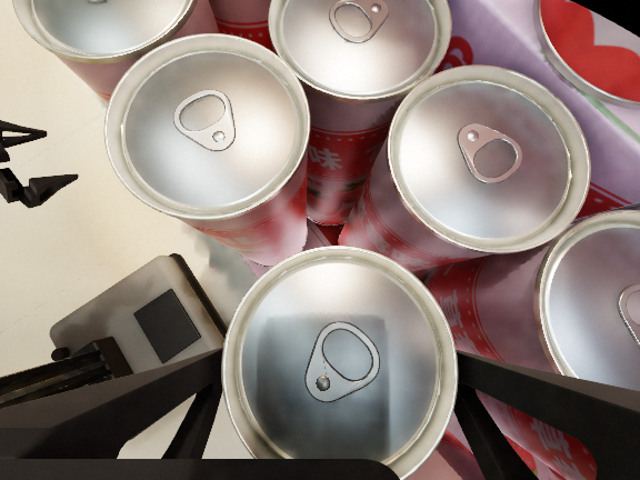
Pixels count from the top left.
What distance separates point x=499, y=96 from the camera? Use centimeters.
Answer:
12.1 centimeters
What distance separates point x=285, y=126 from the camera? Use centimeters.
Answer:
11.4 centimeters
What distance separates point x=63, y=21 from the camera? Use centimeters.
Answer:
11.9 centimeters
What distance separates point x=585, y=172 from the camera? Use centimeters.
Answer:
11.4 centimeters
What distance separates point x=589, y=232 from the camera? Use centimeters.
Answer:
11.2 centimeters
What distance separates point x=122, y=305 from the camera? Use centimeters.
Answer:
95.3 centimeters
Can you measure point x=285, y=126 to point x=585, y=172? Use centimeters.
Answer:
12.0 centimeters
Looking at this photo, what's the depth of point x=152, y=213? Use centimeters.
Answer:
121.1 centimeters
